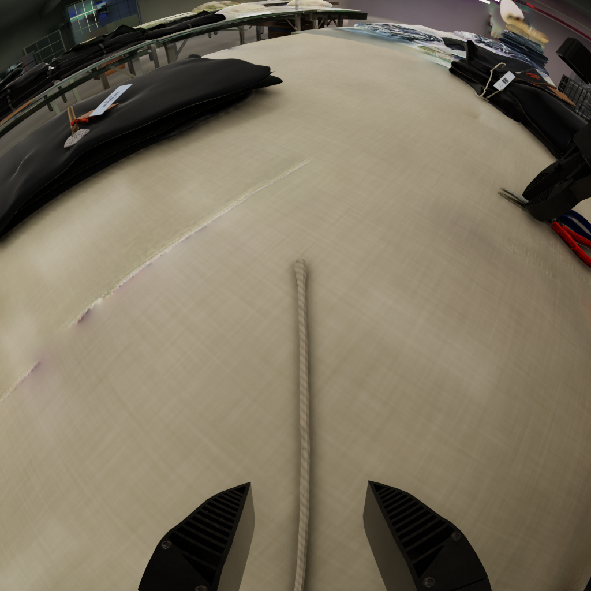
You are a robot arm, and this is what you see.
distance from camera to the spot at x=438, y=533? Answer: 6.7 centimeters, roughly.
between the folded black garment at x=525, y=82 and the folded dark garment at x=194, y=86 which is further from camera Answer: Farther: the folded black garment
Distance from camera to the cord at x=302, y=558: does it exceed 9 centimeters? Yes or no? Answer: Yes
